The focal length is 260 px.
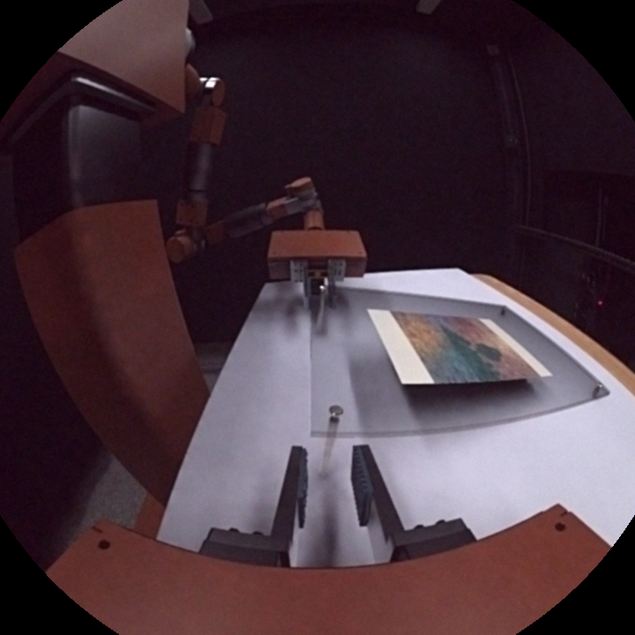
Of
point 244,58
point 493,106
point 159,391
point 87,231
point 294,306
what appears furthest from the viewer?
point 493,106

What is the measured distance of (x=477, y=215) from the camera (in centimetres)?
116.4

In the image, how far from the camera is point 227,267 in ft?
4.160

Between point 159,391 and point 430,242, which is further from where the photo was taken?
point 430,242

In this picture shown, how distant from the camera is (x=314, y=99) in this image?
0.916 m

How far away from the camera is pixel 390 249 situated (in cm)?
125.4

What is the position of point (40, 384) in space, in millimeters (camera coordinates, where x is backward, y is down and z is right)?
(-494, 233, -965)

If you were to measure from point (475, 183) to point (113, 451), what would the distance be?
1.689 metres

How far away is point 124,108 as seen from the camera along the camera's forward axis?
150 millimetres

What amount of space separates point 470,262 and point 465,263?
40 millimetres

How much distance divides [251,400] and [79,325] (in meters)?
0.184

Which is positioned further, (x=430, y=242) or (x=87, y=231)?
(x=430, y=242)

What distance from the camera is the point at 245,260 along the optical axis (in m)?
1.260

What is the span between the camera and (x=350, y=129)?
0.987m

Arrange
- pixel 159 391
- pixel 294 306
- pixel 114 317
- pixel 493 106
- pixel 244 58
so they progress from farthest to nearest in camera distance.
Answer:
pixel 493 106
pixel 244 58
pixel 294 306
pixel 159 391
pixel 114 317

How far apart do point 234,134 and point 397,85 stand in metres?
0.855

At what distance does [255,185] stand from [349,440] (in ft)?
3.967

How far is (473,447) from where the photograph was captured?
0.531 feet

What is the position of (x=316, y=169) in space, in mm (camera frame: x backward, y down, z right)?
(-1079, -698, -6)

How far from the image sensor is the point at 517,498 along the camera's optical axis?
0.359ft

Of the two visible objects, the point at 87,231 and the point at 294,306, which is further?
the point at 294,306

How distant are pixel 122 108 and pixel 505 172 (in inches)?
66.42

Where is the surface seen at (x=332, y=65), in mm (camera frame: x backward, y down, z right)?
(-827, -1231, 71)
